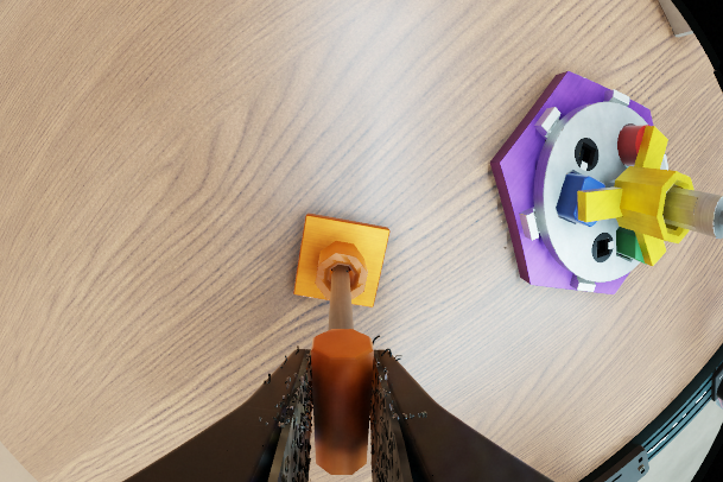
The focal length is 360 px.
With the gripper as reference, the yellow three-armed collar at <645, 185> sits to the right.
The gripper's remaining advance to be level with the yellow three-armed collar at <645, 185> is 65 mm.
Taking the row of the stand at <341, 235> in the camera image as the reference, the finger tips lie below it.
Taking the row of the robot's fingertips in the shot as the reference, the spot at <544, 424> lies below it.
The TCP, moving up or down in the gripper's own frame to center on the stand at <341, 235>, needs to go 10 mm down.
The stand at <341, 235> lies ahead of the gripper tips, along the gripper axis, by 121 mm.
